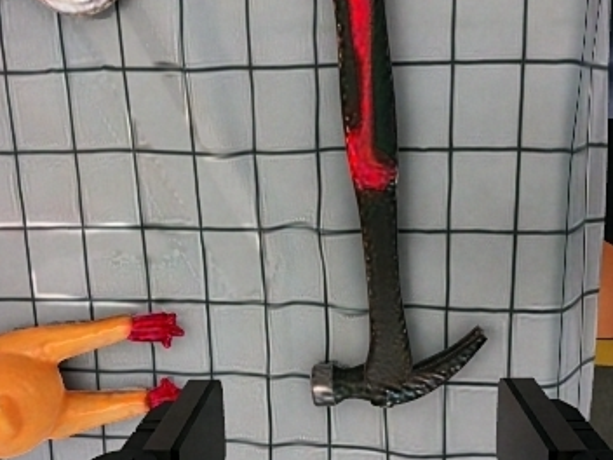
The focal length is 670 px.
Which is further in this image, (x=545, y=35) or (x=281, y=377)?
(x=281, y=377)

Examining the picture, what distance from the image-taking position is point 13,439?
378mm

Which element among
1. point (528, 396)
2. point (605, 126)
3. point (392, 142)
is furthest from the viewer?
point (605, 126)

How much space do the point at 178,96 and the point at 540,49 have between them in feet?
0.668

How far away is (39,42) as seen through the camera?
0.397m

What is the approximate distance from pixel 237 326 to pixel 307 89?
0.149 m

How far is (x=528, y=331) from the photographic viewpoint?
1.289 ft

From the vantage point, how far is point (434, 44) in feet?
1.221

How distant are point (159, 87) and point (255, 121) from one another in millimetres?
58

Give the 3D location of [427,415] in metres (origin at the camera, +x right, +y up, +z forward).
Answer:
(0.075, -0.115, 0.406)

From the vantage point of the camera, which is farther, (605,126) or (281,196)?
(605,126)

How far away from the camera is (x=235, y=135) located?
1.288 feet

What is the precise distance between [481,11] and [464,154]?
0.076 meters

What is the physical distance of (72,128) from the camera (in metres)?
0.405

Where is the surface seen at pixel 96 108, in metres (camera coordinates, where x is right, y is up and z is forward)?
(-0.124, 0.071, 0.400)

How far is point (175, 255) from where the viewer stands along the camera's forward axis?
1.343 feet

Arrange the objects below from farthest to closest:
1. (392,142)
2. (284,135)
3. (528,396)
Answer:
(284,135)
(392,142)
(528,396)

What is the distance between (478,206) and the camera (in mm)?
384

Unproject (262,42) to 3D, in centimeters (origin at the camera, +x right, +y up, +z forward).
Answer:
(-2.5, 10.6, 38.4)

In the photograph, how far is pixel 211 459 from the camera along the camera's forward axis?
13.8cm

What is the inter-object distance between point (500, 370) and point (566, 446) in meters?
0.302

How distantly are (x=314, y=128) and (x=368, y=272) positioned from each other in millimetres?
89
